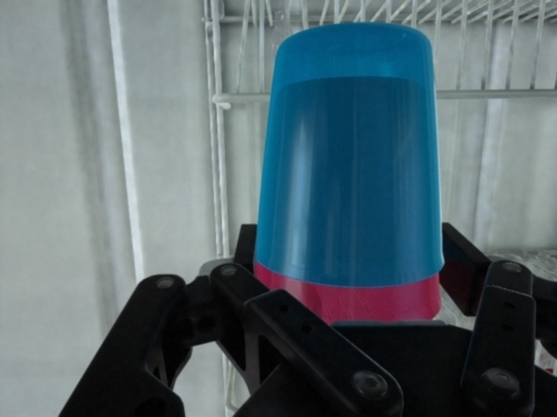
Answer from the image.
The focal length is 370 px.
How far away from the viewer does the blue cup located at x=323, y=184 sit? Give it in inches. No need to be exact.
about 5 in
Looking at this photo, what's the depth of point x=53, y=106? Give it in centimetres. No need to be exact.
about 31 cm
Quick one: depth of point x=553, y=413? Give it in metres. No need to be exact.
about 0.07 m
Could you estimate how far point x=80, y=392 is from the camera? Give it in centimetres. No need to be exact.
about 7 cm
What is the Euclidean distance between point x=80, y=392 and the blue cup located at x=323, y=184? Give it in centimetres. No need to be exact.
about 8 cm
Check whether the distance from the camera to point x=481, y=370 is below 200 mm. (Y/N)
Y
